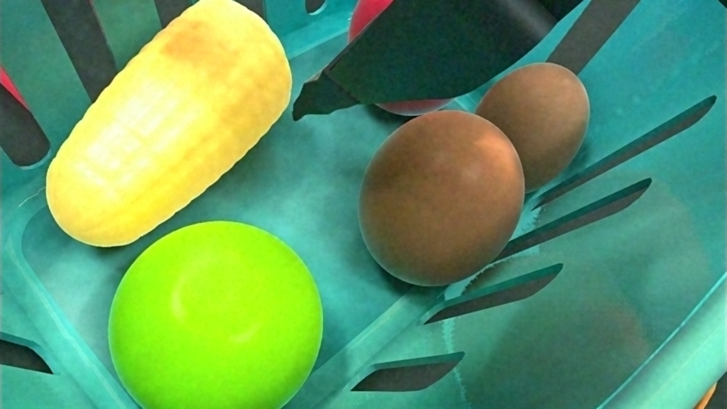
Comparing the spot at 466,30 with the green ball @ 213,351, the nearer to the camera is the spot at 466,30.
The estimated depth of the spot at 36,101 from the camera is 185 mm.
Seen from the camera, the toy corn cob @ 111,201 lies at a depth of 162 mm.
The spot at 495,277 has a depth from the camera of 173 mm.
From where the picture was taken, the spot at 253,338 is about 145 mm away.
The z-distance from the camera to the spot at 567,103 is 187 mm.
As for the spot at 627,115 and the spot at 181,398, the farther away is the spot at 627,115.
